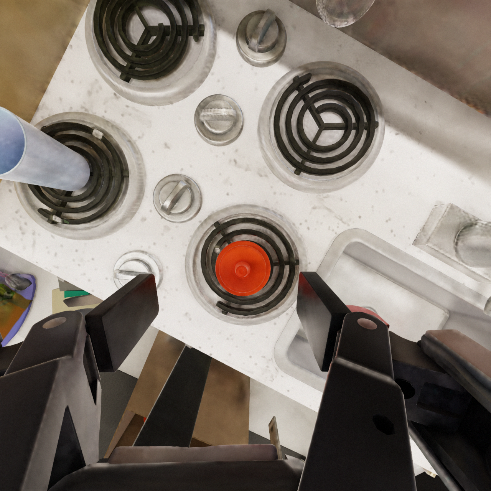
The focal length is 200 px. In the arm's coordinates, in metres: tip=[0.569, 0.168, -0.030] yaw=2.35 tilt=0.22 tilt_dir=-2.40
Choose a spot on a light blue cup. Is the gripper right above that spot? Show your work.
Light blue cup: pixel (23, 160)
Where the gripper would land: (230, 283)
Offset right in the picture ≈ -0.143 m
Offset up in the picture ≈ 0.080 m
Picture right, in the arm's axes = (cos(yaw), sin(yaw)) = (cos(2.35), sin(2.35)) = (-0.703, 0.711)
Picture up, in the arm's axes = (-sin(yaw), cos(yaw)) = (-0.711, -0.703)
Move = offset right * picture right + offset up * picture up = -0.143 * (-0.703, 0.711) + 0.080 * (-0.711, -0.703) = (0.044, -0.158) m
New position = tip + move = (0.569, 0.168) + (0.044, -0.158) = (0.613, 0.010) m
Length of the move = sqrt(0.044^2 + (-0.158)^2) = 0.164 m
Lined up (within 0.02 m)? 0.164 >= 0.02, so no
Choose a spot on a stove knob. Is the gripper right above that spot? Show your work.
Stove knob: pixel (220, 112)
Where the gripper would land: (230, 283)
Offset right in the picture ≈ -0.015 m
Offset up in the picture ≈ 0.150 m
Picture right, in the arm's axes = (cos(yaw), sin(yaw)) = (cos(2.35), sin(2.35)) = (-0.703, 0.711)
Picture up, in the arm's axes = (-sin(yaw), cos(yaw)) = (-0.711, -0.703)
Move = offset right * picture right + offset up * picture up = -0.015 * (-0.703, 0.711) + 0.150 * (-0.711, -0.703) = (-0.096, -0.116) m
New position = tip + move = (0.569, 0.168) + (-0.096, -0.116) = (0.473, 0.052) m
Length of the move = sqrt((-0.096)^2 + (-0.116)^2) = 0.151 m
Lined up (within 0.02 m)? 0.151 >= 0.02, so no
